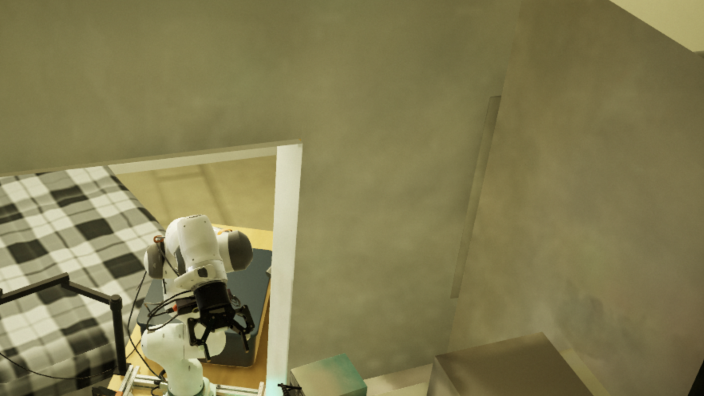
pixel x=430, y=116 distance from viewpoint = 2.04 meters
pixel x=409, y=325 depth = 2.44 meters
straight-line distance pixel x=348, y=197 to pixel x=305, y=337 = 0.46 meters
